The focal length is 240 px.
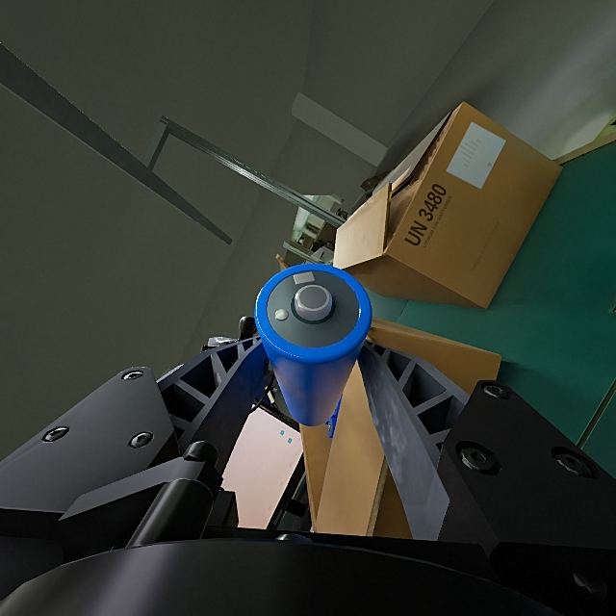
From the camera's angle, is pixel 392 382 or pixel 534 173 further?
pixel 534 173

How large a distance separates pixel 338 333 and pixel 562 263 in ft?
1.566

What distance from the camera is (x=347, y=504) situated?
0.227 meters

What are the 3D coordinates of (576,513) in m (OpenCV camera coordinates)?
(0.035, 0.027, 0.031)

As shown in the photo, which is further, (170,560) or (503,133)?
(503,133)

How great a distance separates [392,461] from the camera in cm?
6.6

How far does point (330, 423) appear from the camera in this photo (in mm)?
522

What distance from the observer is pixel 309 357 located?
0.229ft

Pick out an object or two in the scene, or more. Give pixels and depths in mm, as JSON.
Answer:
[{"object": "brown cardboard box", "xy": [449, 243], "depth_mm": 432}, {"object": "blue cylindrical battery", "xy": [298, 321], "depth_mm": 77}]

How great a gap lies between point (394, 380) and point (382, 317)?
817 mm

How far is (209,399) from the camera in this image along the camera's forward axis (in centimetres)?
6.0

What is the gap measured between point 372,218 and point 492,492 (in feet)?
1.675

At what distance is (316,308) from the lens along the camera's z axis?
7.4 centimetres

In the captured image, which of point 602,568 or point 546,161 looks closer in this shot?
point 602,568

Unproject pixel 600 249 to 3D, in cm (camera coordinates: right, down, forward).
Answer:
(39.5, -7.9, 32.2)

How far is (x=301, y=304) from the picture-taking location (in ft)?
0.247

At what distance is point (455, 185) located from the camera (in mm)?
424

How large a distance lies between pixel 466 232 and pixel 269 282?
1.565 feet
